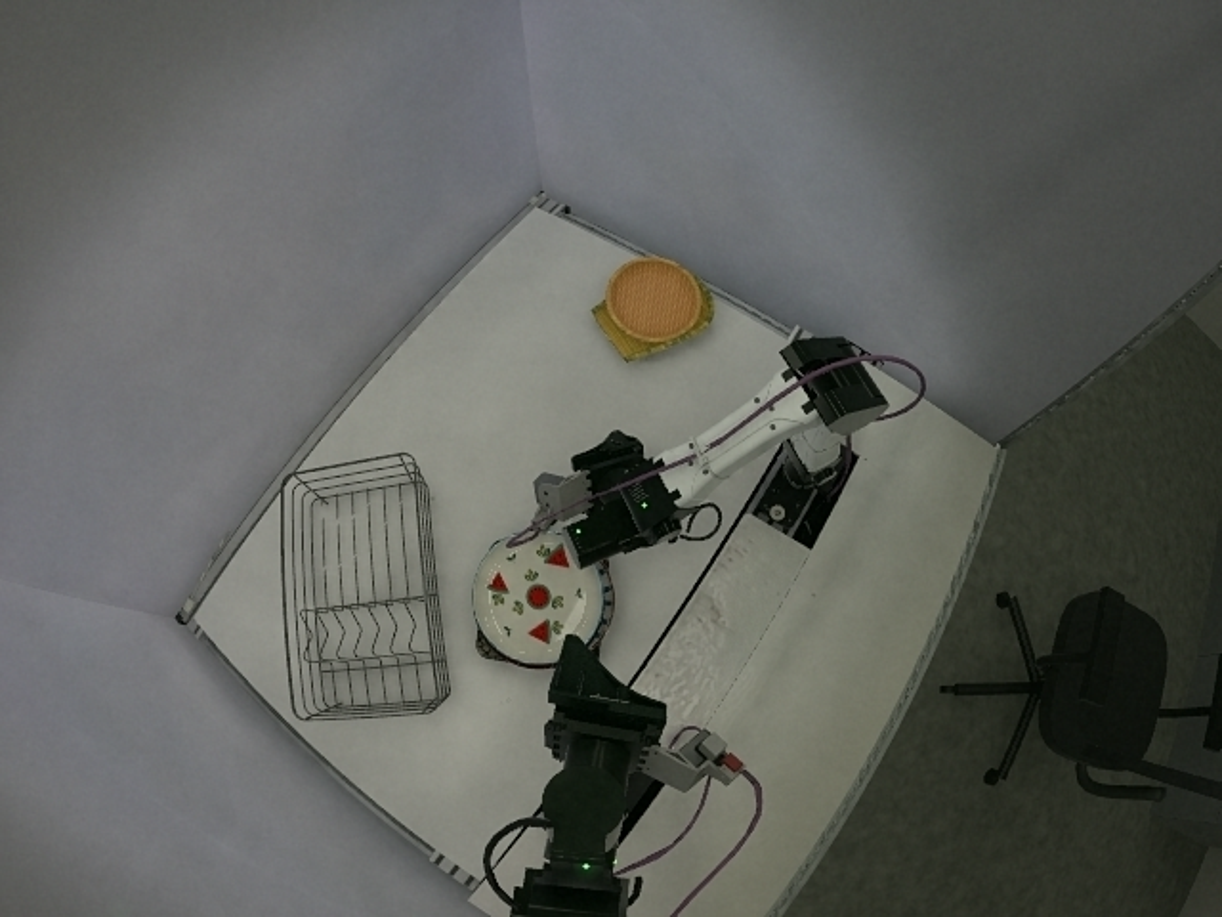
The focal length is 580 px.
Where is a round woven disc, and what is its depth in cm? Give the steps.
Pixel: (634, 289)
Edges: (605, 298), (702, 298)
Apparent size = 702 - 605 = 97 px
Actual size ≈ 18.0 cm
Depth = focal length × actual size / apparent size = 580 × 18.0 / 97 = 107.6 cm
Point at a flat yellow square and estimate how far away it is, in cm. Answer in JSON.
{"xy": [632, 344], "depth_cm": 104.9}
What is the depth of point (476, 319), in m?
1.091
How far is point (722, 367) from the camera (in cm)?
105.1
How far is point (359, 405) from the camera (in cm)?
102.9
